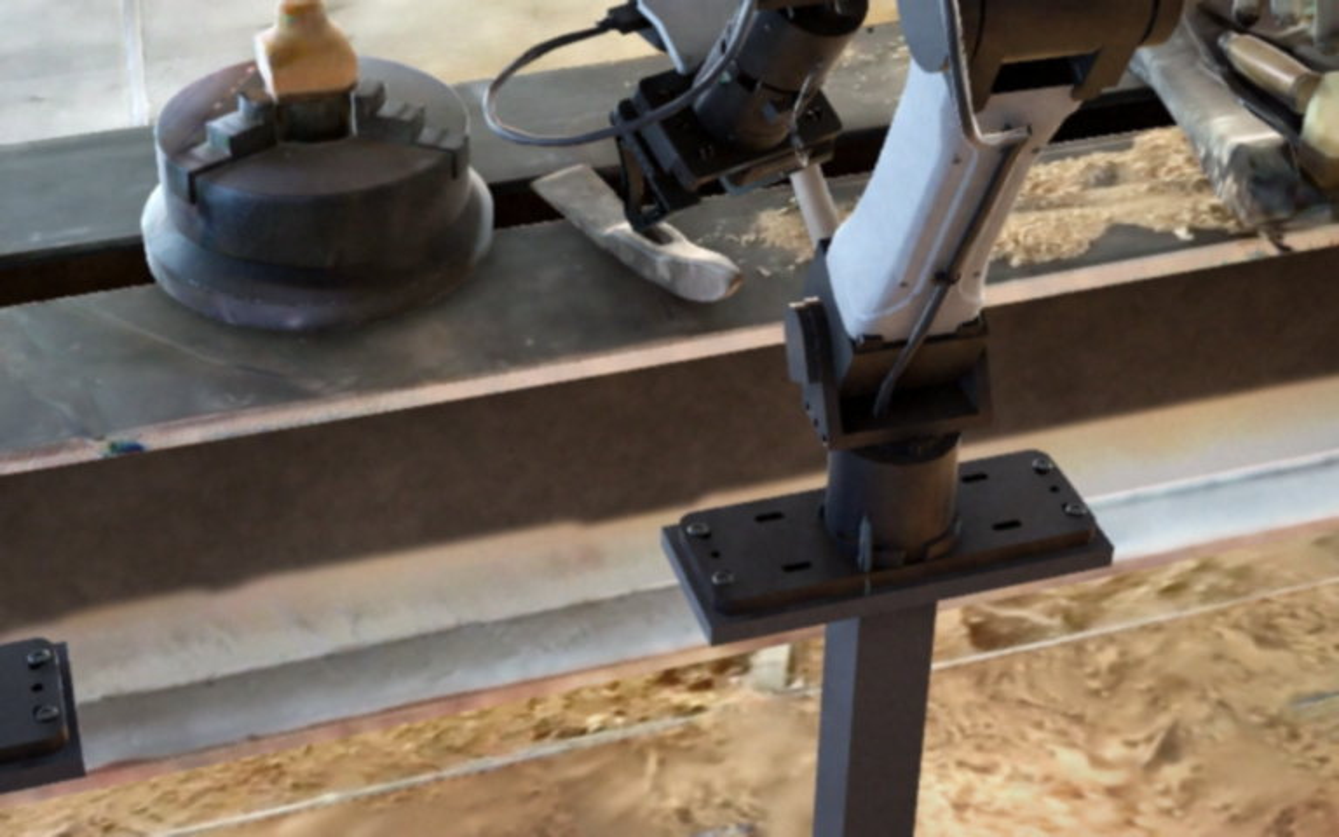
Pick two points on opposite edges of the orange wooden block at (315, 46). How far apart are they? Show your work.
Real span ≈ 5.4 cm
Endpoints: (256, 57), (348, 41)
Span in the image = √((348 - 256)² + (57 - 41)²) = 93 px
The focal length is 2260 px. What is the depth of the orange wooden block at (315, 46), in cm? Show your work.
Depth = focal length · real span / span in the image = 2260 · 5.4 / 93 = 131.2 cm
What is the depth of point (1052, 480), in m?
1.144
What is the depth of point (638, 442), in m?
1.392
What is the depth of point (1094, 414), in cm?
149.6
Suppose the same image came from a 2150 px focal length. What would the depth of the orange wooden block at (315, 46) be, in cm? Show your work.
Depth = focal length · real span / span in the image = 2150 · 5.4 / 93 = 124.8 cm
